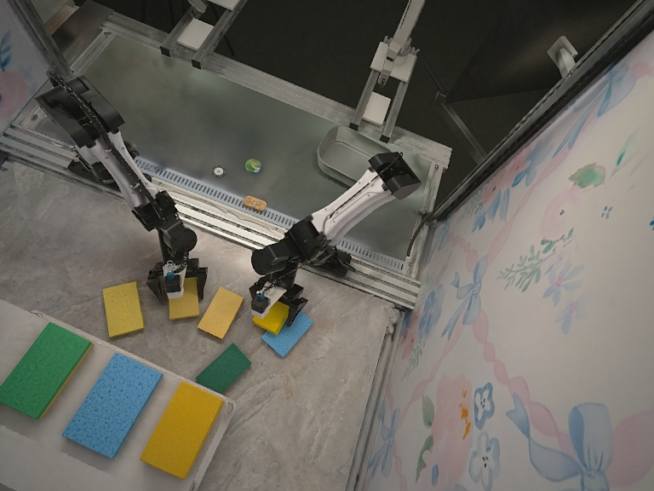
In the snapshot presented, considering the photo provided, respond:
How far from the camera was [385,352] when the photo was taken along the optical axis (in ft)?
3.389

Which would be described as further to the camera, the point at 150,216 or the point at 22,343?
the point at 150,216

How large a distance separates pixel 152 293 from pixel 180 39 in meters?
0.849

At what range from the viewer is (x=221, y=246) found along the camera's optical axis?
1019mm

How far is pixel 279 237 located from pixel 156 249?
0.327 metres

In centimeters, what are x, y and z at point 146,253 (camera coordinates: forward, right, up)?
(97.5, -47.2, -2.1)

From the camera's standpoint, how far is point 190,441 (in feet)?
1.701

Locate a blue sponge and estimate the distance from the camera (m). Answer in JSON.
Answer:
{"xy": [113, 406], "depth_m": 0.527}

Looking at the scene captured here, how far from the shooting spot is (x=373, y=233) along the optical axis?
1.116 m

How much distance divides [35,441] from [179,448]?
0.196m

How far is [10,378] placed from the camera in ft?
1.683

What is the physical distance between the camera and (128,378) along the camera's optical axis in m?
0.543

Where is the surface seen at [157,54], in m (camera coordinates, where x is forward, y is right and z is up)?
(1.214, -0.552, 0.621)

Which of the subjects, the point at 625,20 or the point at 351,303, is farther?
the point at 351,303

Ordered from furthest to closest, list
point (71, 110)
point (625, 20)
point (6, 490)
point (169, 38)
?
point (169, 38) → point (6, 490) → point (71, 110) → point (625, 20)

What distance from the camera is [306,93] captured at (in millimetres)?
1278

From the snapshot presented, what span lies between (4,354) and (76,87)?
1.492 ft

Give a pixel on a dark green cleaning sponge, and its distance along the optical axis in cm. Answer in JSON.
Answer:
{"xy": [214, 380], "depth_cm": 87.6}

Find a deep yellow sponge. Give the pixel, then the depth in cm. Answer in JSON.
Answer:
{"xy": [186, 403], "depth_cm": 53.5}

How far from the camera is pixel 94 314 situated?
90.0 centimetres
